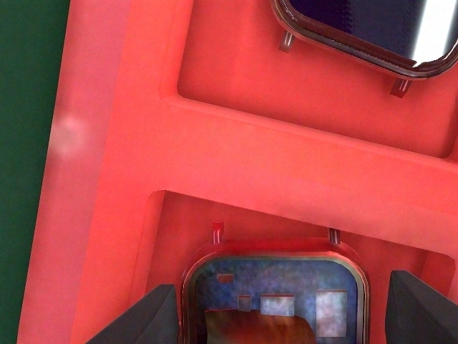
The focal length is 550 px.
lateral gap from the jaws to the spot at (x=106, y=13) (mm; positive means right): -29
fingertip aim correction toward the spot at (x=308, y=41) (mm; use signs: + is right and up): +4, +47
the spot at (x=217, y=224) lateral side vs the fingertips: left
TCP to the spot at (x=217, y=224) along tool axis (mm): 6
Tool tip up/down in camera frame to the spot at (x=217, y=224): up
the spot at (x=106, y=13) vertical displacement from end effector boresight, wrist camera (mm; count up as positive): +52
